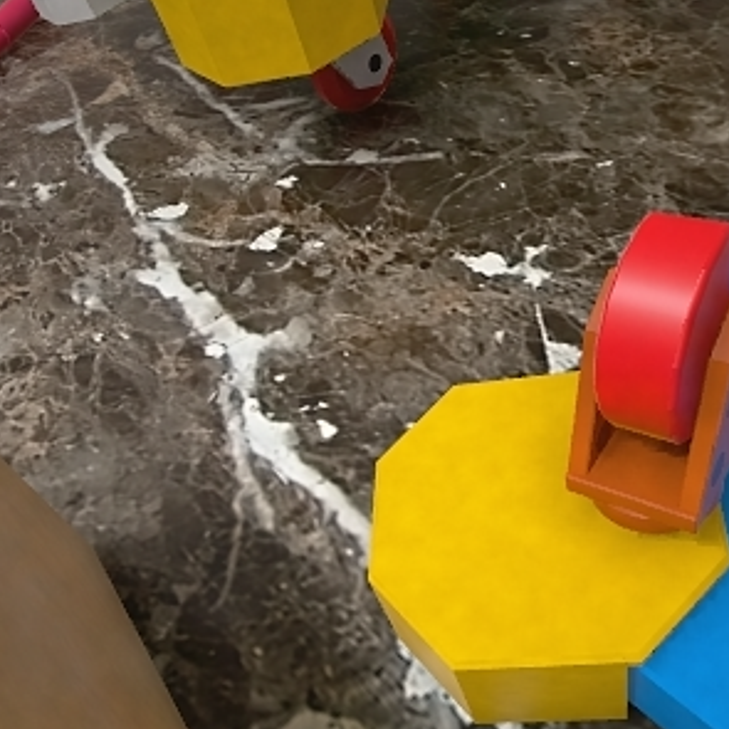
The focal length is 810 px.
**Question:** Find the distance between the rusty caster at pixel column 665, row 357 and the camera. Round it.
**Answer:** 9 cm

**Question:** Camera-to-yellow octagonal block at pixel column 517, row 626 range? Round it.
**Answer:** 11 cm

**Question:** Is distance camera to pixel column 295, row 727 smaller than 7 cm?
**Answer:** no

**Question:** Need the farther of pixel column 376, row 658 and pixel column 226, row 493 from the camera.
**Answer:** pixel column 226, row 493

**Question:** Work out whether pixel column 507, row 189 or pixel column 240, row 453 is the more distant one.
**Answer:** pixel column 507, row 189

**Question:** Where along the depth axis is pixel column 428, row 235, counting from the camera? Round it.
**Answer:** 21 cm

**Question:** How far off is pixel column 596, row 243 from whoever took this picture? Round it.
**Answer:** 19 cm

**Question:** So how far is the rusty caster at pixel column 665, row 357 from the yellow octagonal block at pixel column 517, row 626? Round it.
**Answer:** 4 cm

